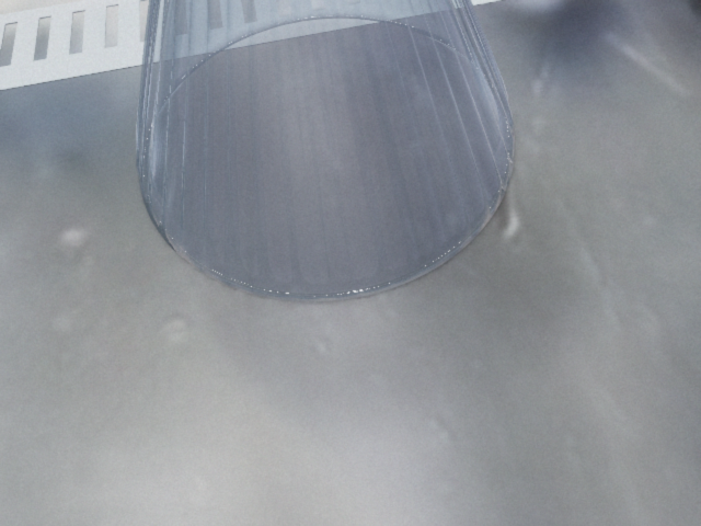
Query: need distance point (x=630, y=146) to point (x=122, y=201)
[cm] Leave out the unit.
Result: 14.9
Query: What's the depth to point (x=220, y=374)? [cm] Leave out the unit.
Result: 13.8
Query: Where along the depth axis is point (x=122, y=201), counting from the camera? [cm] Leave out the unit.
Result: 16.7
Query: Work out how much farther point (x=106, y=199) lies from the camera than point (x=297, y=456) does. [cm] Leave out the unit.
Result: 4.0
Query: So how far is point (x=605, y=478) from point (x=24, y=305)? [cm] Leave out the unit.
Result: 14.8
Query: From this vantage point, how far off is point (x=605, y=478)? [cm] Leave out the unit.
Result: 12.1
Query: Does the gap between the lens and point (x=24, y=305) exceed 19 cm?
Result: No
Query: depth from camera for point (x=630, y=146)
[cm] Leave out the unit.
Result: 16.5
